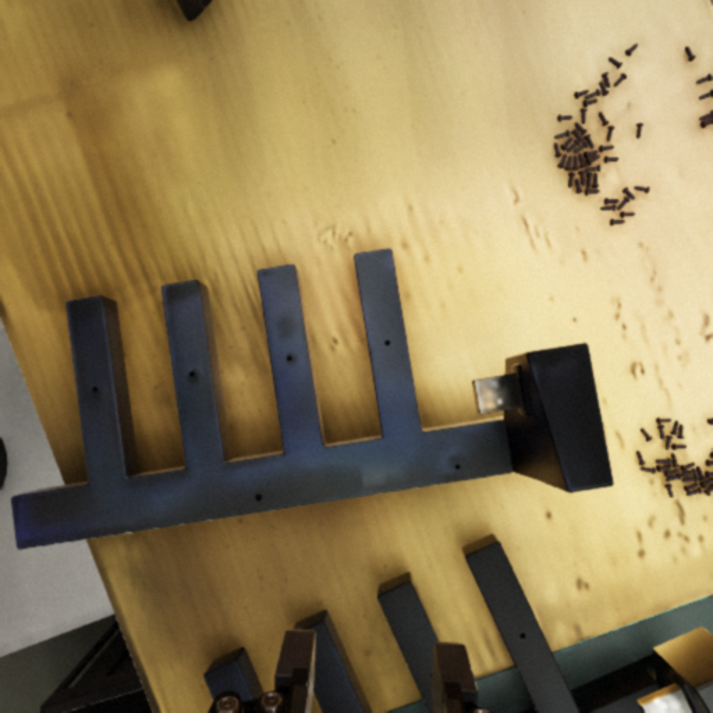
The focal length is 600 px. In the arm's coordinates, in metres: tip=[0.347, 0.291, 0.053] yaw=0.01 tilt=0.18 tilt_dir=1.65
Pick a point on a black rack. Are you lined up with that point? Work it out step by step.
Black rack: at (547, 398)
Where the gripper would land: (370, 540)
Offset right in the image ≈ 0.050 m
Offset up in the image ≈ 0.074 m
Image right, in the arm's axes = (cos(yaw), sin(yaw)) = (cos(0.01), sin(0.01)) = (1.000, 0.010)
Image up, in the arm's axes = (-sin(yaw), cos(yaw)) = (-0.010, 1.000)
Move = offset right × image right + offset up × image up = 0.050 × (1.000, 0.010) + 0.074 × (-0.010, 1.000) = (0.049, 0.074) m
New position = tip + move = (0.347, 0.291) + (0.049, 0.074) = (0.396, 0.365) m
Distance to move = √(0.049² + 0.074²) = 0.089 m
Lined up (within 0.02 m)? 0.089 ≥ 0.02, so no
